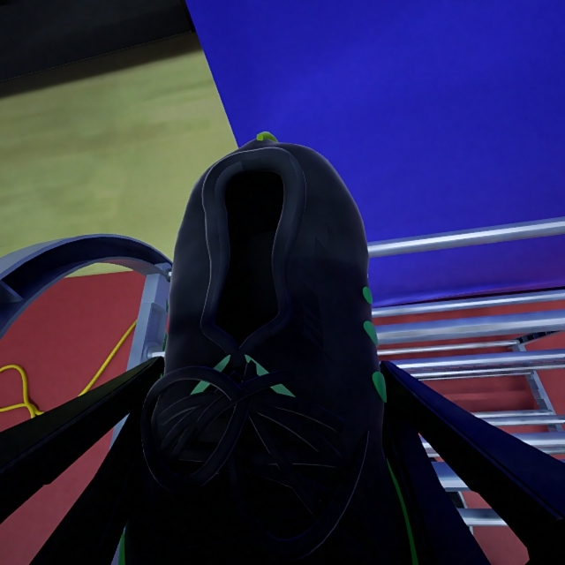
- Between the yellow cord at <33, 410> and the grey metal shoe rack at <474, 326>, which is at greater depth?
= yellow cord
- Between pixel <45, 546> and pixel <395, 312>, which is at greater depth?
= pixel <395, 312>
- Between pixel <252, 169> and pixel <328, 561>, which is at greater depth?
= pixel <252, 169>
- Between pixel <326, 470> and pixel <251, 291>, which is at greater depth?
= pixel <251, 291>
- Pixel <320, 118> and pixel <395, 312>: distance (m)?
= 0.236
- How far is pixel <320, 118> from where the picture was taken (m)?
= 0.205
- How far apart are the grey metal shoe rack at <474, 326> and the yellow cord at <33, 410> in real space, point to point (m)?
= 1.061
